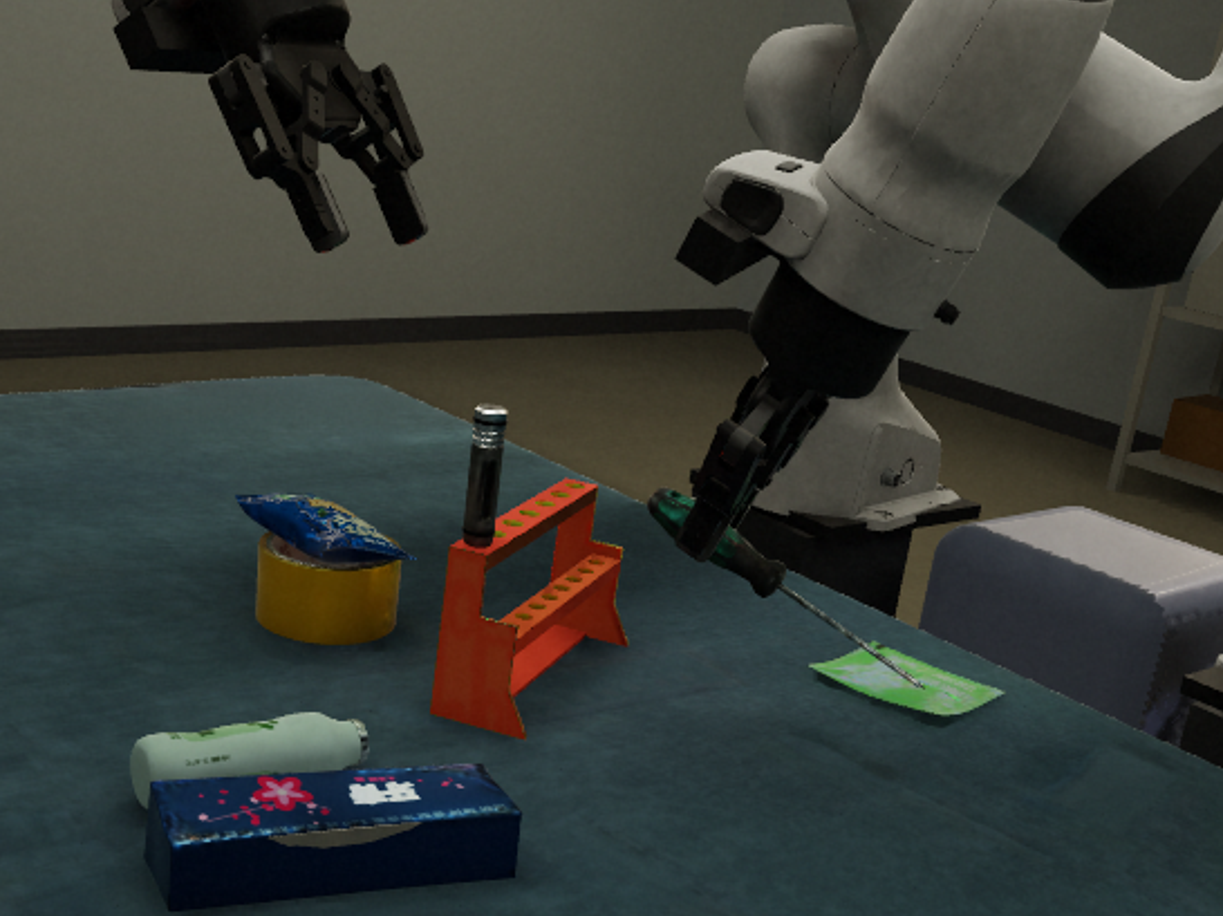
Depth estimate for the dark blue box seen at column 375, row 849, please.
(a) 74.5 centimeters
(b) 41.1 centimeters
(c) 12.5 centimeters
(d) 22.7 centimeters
(a)
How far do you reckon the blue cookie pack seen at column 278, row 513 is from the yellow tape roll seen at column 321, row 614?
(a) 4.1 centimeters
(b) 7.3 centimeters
(b)
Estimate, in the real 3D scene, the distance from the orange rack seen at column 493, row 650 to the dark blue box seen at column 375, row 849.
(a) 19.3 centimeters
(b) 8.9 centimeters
(a)
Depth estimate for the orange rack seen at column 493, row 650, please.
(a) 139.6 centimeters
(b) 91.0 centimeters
(b)
